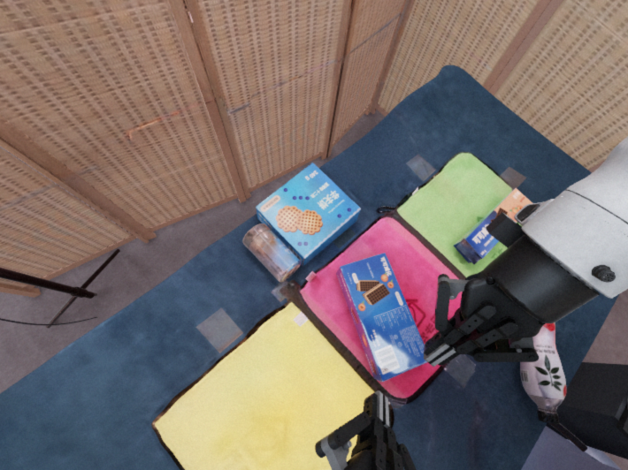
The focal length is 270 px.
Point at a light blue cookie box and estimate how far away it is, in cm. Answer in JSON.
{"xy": [323, 208], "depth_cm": 55.7}
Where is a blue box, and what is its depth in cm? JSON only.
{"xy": [382, 337], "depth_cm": 48.3}
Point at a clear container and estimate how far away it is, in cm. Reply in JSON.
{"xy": [284, 260], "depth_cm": 50.3}
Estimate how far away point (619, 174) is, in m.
0.202
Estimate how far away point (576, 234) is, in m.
0.210
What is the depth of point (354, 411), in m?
0.484
